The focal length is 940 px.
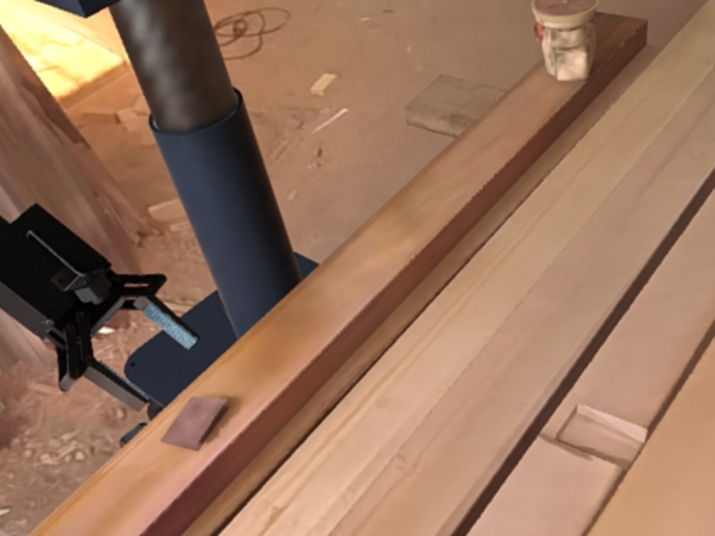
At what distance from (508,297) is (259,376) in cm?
32.1

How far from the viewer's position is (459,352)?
42.31 inches

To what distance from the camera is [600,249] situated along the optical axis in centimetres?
118.0

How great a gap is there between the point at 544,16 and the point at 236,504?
2.779ft

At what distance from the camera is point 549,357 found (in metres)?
1.045

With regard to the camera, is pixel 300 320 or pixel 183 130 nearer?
pixel 300 320

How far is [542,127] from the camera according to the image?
4.424ft

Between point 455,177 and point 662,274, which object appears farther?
point 455,177

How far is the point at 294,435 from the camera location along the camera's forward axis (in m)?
1.016

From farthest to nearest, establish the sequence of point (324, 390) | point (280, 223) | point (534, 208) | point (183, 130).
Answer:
1. point (280, 223)
2. point (183, 130)
3. point (534, 208)
4. point (324, 390)

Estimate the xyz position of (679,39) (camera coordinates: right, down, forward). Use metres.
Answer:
(0.549, -0.390, 1.585)

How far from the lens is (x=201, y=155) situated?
1.521m

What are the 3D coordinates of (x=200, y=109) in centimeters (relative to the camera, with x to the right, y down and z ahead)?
(-24.2, -24.5, 148.6)

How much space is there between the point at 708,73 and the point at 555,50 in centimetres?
27.2

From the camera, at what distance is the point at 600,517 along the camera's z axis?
2.849 feet

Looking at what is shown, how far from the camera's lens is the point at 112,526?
0.901 m

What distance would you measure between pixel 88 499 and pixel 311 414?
247 mm
